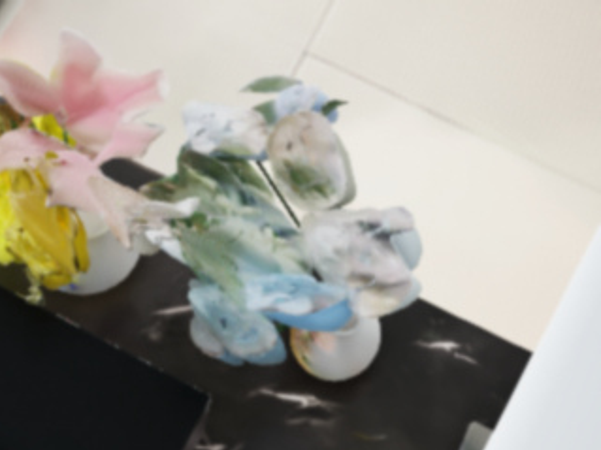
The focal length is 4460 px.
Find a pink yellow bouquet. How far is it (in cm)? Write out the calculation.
Position in the image: (63, 151)
Opposite edges: (66, 28), (77, 293)
Size in pixels = √((77 - 66)² + (293 - 28)²) = 265 px
Physical size ≈ 21.9 cm
Distance = focal length × physical size / size in pixels = 4460 × 21.9 / 265 = 368.6 cm
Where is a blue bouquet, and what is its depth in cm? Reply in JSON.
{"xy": [351, 258], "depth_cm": 341.1}
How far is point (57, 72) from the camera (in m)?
3.484
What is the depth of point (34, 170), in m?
3.436
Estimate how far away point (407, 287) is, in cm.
340.8
